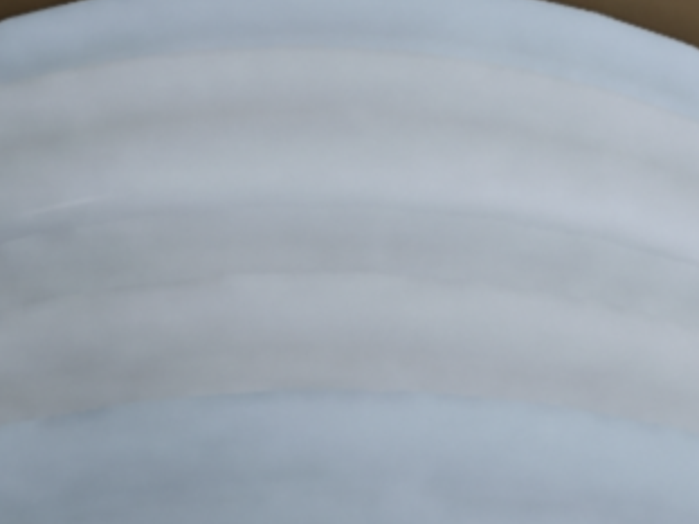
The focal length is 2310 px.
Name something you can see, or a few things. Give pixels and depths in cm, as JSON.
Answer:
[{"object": "white lid", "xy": [594, 167], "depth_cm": 8.3}]

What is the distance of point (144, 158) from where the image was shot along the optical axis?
0.081 m

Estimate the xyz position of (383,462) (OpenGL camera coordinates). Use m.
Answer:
(0.001, -0.006, -0.067)

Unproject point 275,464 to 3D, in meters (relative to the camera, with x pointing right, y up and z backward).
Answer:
(-0.002, -0.006, -0.067)

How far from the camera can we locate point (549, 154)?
0.272ft

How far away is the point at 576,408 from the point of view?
0.071 meters

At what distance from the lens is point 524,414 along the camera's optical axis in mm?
69

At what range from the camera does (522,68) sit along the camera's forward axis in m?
0.088

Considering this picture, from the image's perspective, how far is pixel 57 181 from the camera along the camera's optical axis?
0.081 metres

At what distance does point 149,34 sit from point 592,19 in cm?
1.8

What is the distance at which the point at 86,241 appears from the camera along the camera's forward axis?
79mm

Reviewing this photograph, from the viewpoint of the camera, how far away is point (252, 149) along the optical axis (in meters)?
0.081
